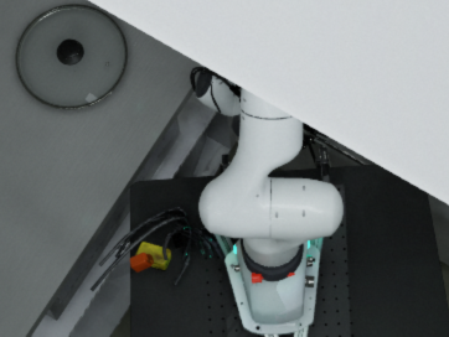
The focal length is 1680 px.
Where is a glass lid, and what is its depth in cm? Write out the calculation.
Position in the image: (62, 63)
Opposite edges: (14, 56), (127, 56)
Size in the image = 127 - 14 = 113 px
Physical size: about 24.1 cm
Distance from the camera = focal length * physical size / size in the image = 1680 * 24.1 / 113 = 358.3 cm
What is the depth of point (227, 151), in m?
4.33
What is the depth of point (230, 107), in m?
3.38
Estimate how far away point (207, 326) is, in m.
3.30
